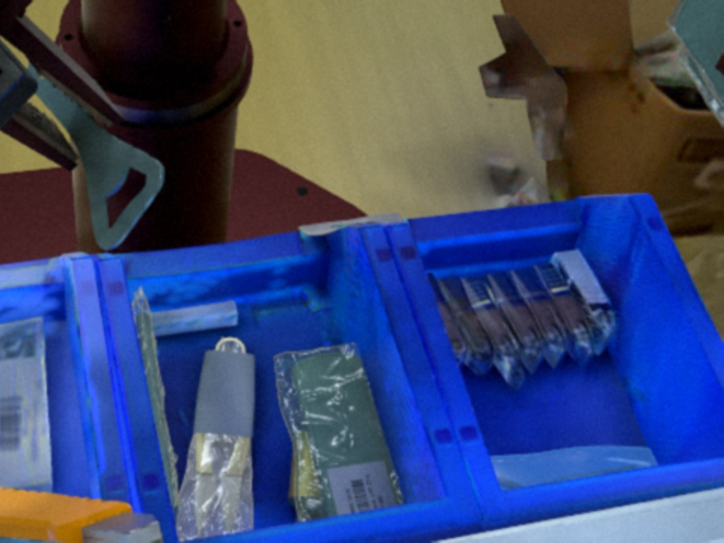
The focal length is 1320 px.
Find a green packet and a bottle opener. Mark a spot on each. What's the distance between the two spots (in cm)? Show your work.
Green packet: pixel (332, 448), depth: about 55.6 cm
Bottle opener: pixel (94, 150), depth: about 44.0 cm
Difference in the image plane: about 14.5 cm
Depth difference = 55.6 - 44.0 = 11.6 cm
Straight-line distance = sqrt(difference in the image plane^2 + depth difference^2) = sqrt(14.5^2 + 11.6^2) = 18.6 cm
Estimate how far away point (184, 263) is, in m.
0.600
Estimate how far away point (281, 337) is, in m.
0.609
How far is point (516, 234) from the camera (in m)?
0.623
